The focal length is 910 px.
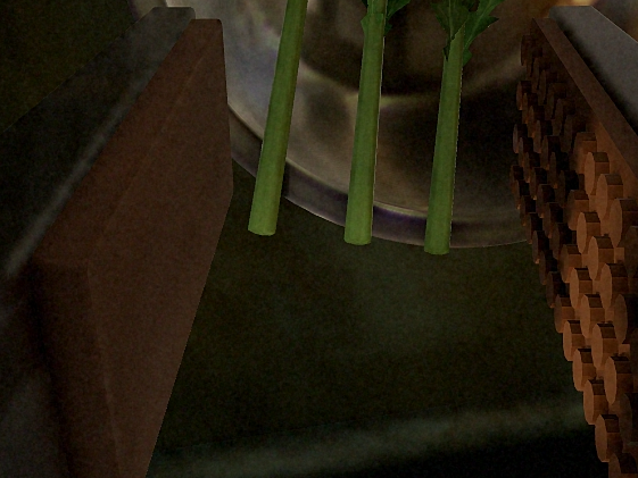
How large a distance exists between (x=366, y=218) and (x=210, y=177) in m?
0.199

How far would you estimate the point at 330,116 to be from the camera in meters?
0.376

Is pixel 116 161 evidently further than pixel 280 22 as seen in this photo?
No

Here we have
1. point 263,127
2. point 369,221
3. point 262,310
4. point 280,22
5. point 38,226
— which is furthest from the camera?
point 262,310

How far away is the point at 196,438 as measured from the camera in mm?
394

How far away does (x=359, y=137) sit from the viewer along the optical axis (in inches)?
11.60

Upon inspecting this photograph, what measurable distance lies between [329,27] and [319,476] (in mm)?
190

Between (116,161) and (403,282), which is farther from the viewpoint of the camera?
(403,282)

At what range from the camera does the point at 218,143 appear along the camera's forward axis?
3.71 inches

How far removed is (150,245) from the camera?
6.4 cm

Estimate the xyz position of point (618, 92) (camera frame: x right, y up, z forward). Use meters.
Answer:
(0.023, 0.011, 0.070)

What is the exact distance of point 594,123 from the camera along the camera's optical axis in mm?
68

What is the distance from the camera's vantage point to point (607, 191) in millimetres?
60

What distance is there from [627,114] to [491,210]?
0.254 meters

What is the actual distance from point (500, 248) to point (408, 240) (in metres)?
0.114

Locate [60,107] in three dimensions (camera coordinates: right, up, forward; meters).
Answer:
(-0.019, 0.010, 0.069)

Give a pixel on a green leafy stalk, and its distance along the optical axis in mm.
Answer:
[263,220], 277 mm

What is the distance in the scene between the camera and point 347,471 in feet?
1.303
